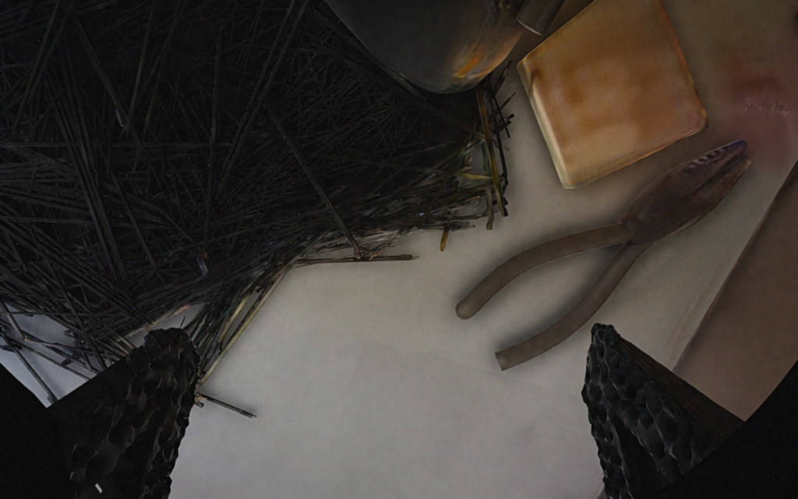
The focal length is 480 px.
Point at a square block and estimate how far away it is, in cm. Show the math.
Pixel: (584, 103)
Opposite edges: (580, 11), (638, 159)
Apparent size = √((638 − 580)² + (159 − 11)²) = 159 px
Real size ≈ 7.1 cm
Distance = focal length × real size ÷ apparent size = 480 × 7.1 ÷ 159 = 21.4 cm
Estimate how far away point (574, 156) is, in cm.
21.8
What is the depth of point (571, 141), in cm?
21.7
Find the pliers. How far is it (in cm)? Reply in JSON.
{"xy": [643, 223], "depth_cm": 22.6}
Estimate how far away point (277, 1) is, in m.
0.210
